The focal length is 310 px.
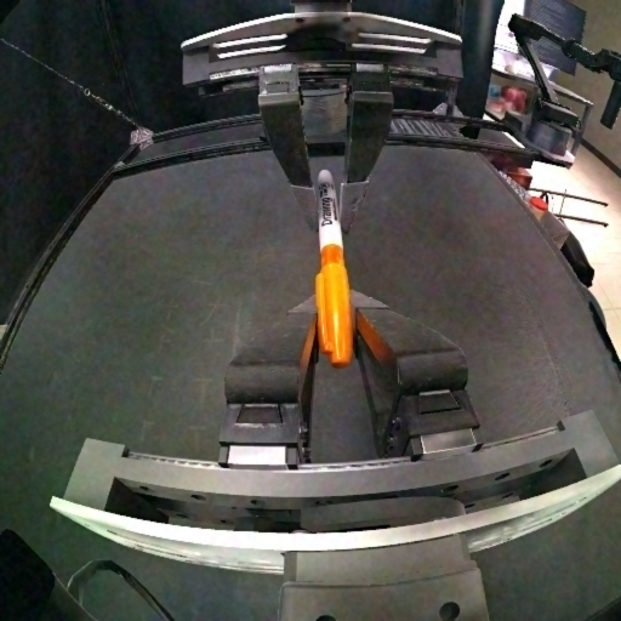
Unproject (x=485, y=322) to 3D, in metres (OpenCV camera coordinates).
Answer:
(0.166, 0.011, 0.261)

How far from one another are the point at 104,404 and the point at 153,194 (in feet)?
1.18

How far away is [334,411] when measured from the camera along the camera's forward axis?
22.3cm

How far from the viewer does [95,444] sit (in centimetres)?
6.6

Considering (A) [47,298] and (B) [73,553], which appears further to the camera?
(A) [47,298]

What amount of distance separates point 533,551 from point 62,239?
0.69 m

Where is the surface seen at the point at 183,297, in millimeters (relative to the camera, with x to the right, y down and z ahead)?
(-131, -13, 301)

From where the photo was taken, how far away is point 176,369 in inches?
9.89

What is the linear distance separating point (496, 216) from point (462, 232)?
8.0 cm

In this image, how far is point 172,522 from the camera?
173 millimetres

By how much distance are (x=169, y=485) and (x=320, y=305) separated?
0.293 ft

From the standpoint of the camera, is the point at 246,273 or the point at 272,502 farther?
the point at 246,273

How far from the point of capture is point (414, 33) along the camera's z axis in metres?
0.11

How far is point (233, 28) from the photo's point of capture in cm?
10.3

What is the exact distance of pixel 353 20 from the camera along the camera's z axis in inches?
3.91

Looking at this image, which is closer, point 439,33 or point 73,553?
point 439,33

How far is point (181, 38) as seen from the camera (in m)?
0.43
